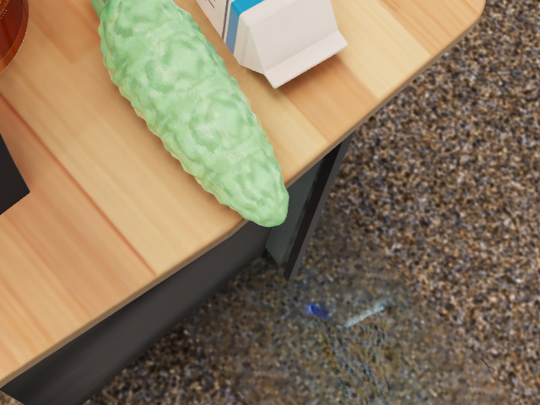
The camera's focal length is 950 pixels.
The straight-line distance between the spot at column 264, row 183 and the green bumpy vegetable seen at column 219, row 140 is 23 millimetres.
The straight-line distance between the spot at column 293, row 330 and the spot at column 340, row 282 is 66 millimetres.
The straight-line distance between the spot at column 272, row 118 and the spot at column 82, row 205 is 84 millimetres.
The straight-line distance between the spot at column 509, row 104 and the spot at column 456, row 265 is 184 millimetres.
